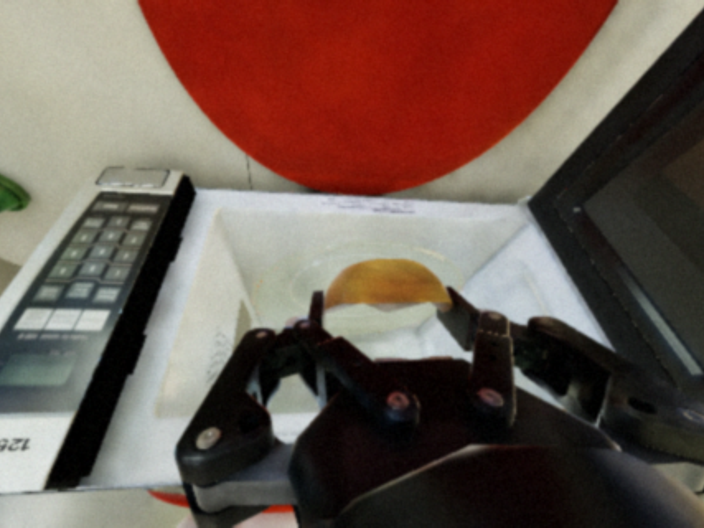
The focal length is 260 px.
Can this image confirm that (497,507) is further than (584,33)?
No

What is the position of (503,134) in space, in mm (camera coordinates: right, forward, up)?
(168, 308, 147)

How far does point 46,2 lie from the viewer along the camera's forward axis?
0.600 ft

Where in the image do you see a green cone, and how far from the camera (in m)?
(0, 193), 0.295 m

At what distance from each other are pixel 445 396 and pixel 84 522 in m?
0.72

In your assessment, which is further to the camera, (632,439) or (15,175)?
(15,175)

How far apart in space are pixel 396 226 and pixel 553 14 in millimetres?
225

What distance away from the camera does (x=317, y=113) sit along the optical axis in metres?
0.27

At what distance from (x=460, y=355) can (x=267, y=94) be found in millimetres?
532

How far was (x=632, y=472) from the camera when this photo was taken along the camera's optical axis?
0.128 feet

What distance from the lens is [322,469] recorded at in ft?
0.20

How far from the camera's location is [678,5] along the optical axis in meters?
0.23

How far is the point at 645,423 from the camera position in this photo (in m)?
0.07

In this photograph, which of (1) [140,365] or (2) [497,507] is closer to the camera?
(2) [497,507]

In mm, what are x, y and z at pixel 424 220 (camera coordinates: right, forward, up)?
(90, 345, 57)

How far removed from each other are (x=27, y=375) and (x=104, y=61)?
257 mm

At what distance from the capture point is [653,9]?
230 millimetres

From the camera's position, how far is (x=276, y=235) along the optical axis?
1.138ft
